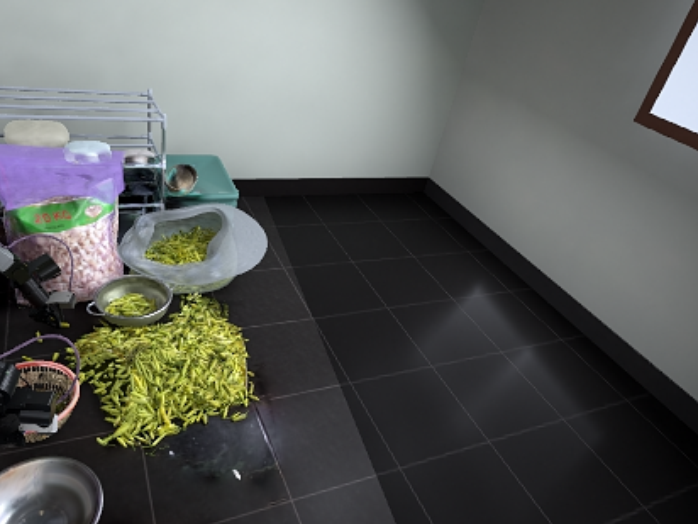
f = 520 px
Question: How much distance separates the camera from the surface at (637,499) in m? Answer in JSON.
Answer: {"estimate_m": 1.60}

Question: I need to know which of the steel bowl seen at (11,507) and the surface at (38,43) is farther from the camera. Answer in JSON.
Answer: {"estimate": "surface at (38,43)"}

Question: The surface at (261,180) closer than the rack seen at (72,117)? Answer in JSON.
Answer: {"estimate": false}

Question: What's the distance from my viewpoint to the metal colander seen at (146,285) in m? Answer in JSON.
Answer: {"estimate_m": 1.85}

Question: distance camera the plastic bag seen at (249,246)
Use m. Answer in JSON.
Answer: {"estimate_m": 1.93}

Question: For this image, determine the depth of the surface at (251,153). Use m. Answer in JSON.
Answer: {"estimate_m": 2.55}

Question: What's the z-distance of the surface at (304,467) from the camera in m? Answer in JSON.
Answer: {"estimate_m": 1.44}

